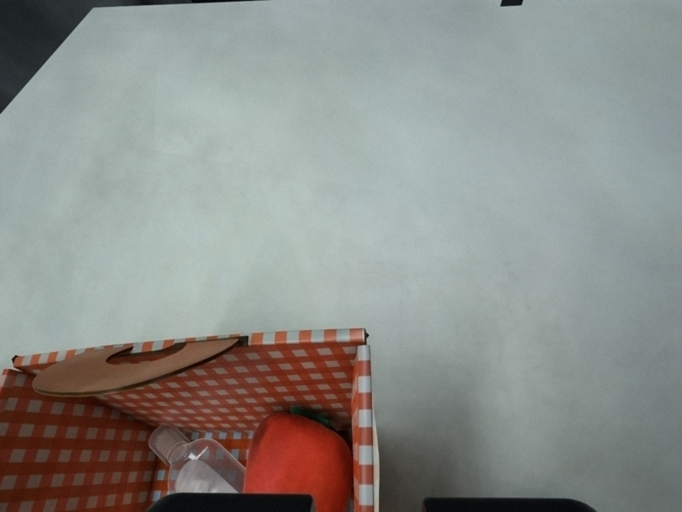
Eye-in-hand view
Seen from the camera, the surface at (156, 331) lies at a depth of 29.9 cm.
Of the surface at (272, 109) and the surface at (487, 127), the one nearer the lens is the surface at (487, 127).
Depth comparison of the surface at (191, 298) and the surface at (167, 88): the farther is the surface at (167, 88).
From where the picture was taken, the surface at (62, 312) is about 33.7 cm away.
The camera's distance to the surface at (415, 205) comes out to 28.2 cm.
